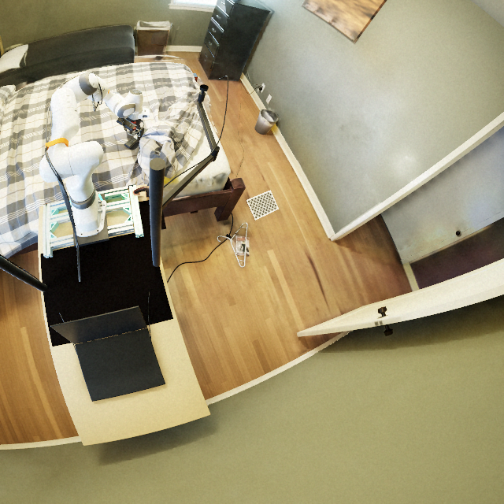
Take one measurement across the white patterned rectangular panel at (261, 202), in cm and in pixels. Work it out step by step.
Physical size ≈ 19.3 cm
Opposite edges: (258, 195), (266, 214)
Size in the image = √((266 − 258)² + (214 − 195)²) = 21 px
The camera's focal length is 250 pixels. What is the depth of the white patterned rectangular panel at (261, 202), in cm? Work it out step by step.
Distance = focal length × physical size / size in the image = 250 × 19.3 / 21 = 229.8 cm
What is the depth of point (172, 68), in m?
1.678
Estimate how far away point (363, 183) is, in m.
1.909
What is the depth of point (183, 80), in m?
1.643
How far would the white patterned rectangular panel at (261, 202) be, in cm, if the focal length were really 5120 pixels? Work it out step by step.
Distance = focal length × physical size / size in the image = 5120 × 19.3 / 21 = 4705.5 cm
